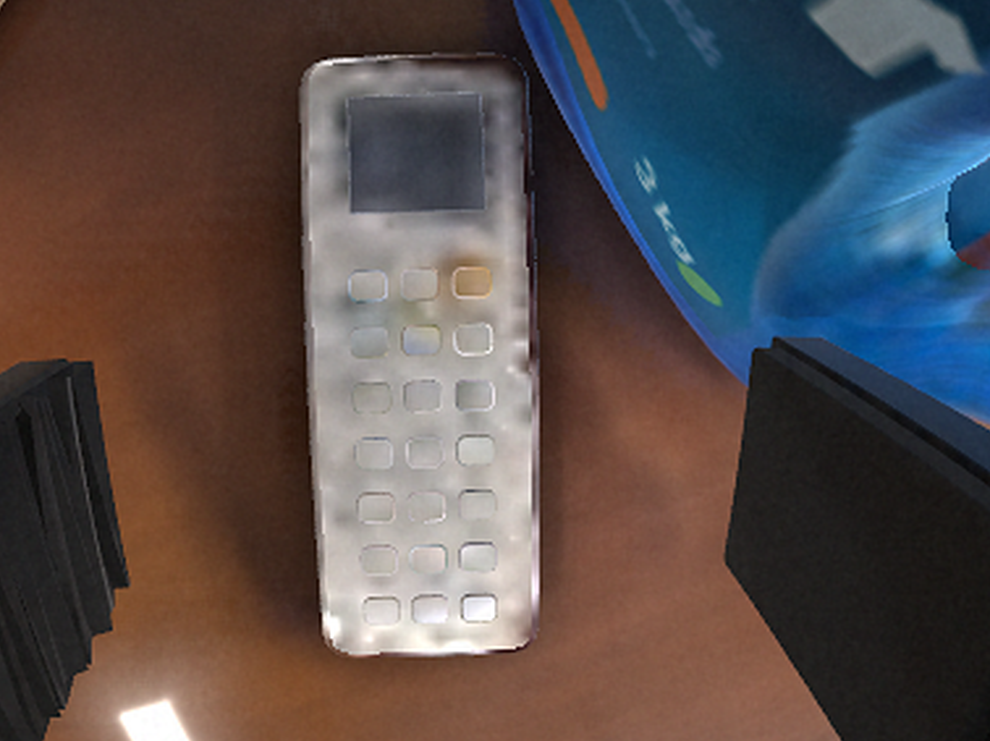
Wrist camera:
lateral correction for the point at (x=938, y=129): right by 7cm
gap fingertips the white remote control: 8cm
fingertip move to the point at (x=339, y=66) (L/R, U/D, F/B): left by 2cm / up by 5cm / forward by 10cm
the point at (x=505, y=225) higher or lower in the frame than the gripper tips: higher
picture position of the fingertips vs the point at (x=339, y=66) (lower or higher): lower
